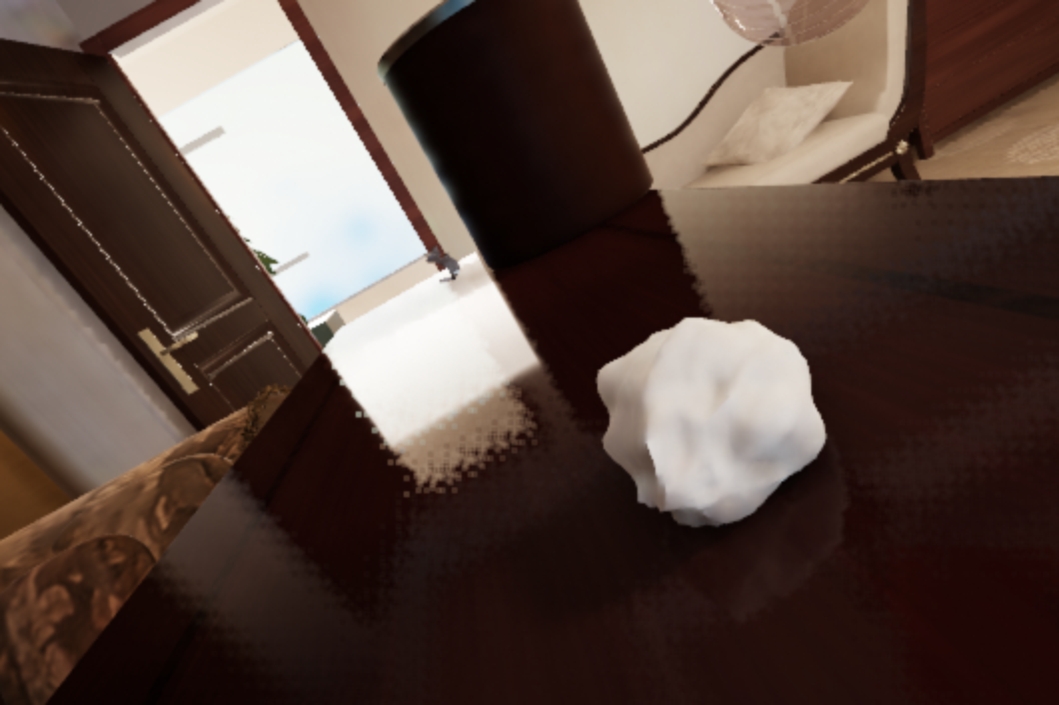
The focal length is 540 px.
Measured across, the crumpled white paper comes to 5.4 cm.
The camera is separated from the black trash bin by 52.3 cm.
